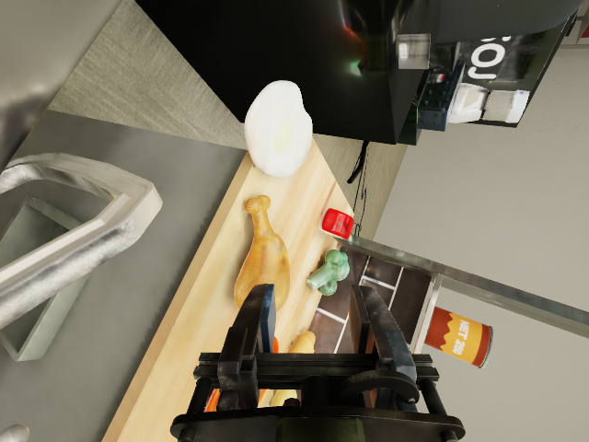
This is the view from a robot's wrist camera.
**Question:** I need to know if the red orange cylindrical container at pixel (450, 329) is closer than 400 millimetres to the camera.
**Answer:** Yes.

**Question:** How far back from the lens is point (417, 83) (millimeters)?
**Answer:** 671 millimetres.

**Question:** What's the distance to the white fried egg at pixel (270, 132) from the camera position (millimeters)?
**Answer:** 177 millimetres.

